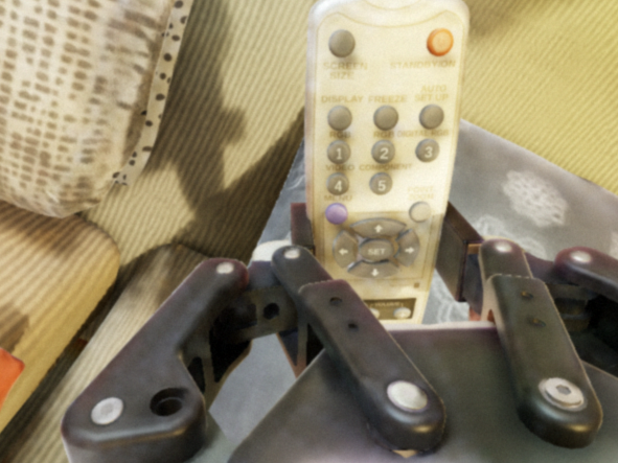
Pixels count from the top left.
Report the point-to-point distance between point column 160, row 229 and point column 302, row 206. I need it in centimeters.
33.5 centimetres.
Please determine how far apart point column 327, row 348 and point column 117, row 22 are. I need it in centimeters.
23.0 centimetres.
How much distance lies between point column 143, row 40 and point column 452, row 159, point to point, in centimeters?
20.1 centimetres.
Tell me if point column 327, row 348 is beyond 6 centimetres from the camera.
Yes.
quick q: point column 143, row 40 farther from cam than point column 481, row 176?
No.
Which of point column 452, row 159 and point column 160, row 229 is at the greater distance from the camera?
Point column 160, row 229.
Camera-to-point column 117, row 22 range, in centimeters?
23.4 centimetres.
